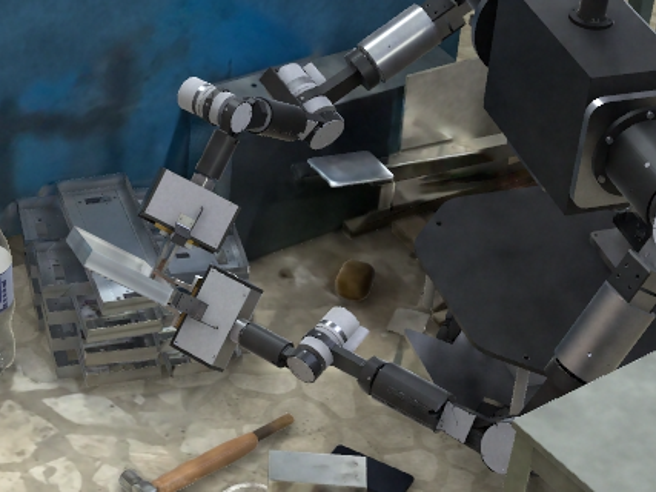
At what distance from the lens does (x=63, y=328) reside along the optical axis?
10.823ft

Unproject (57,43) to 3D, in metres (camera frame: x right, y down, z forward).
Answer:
(-0.491, -0.367, 3.170)

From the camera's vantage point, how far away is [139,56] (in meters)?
3.296

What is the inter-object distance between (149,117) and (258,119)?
22.31 inches

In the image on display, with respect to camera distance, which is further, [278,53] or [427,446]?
[278,53]

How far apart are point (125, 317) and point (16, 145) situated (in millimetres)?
400

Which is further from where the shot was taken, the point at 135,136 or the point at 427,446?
the point at 135,136

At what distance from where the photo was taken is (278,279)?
3.488 meters

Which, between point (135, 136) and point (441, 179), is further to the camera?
point (441, 179)

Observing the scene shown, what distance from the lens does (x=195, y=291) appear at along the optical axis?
2686 mm

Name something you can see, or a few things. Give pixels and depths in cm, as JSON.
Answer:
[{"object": "silver metal channel plate", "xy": [96, 260], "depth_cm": 256.0}, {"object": "hammer", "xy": [243, 442], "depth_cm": 305.3}, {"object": "grey metal tray", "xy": [53, 214], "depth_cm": 330.8}]

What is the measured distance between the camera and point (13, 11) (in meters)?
3.076

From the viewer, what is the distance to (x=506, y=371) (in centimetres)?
310.6

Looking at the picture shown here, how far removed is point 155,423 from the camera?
3.122m

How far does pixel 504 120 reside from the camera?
113.87 inches

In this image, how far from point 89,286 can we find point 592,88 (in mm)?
1018

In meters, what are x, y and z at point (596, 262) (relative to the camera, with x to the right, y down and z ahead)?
(0.474, 0.028, 3.073)

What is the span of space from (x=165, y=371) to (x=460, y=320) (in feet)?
2.054
